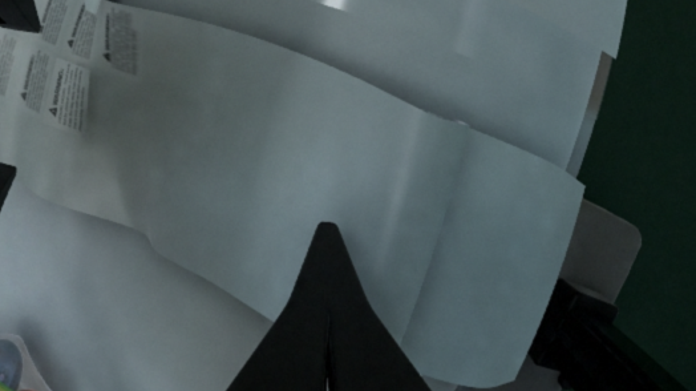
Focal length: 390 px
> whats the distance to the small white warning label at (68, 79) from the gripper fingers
Close to 12.2 cm.
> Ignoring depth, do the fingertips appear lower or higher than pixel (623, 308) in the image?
In the image, the fingertips appear higher than pixel (623, 308).
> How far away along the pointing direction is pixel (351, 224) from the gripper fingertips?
About 1.0 cm along the axis.
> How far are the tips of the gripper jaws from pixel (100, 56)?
About 11.4 cm straight-line.
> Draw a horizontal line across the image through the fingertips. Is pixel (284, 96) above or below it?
Pixel (284, 96) appears above the fingertips in the image.
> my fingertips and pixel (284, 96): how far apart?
The fingertips are 4.9 cm from pixel (284, 96).
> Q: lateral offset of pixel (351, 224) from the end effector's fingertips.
Estimate: 0.7 cm right.
